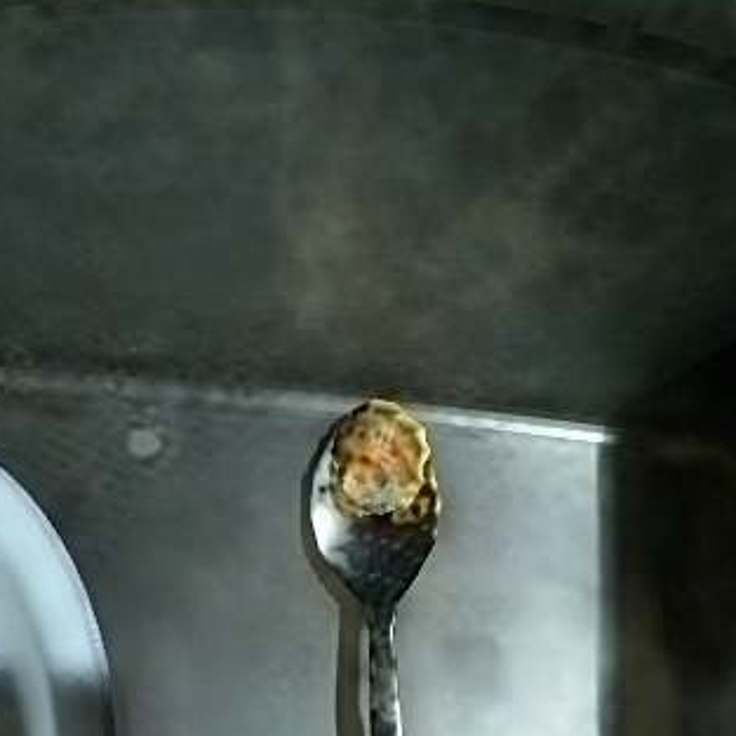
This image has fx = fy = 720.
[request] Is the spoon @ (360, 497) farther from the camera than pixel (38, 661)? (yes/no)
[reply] yes
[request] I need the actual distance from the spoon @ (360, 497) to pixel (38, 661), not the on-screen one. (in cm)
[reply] 9
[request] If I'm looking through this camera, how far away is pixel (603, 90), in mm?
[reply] 136
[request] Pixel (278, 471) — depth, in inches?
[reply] 8
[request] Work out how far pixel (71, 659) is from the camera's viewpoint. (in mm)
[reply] 131
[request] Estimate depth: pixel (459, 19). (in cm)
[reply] 13
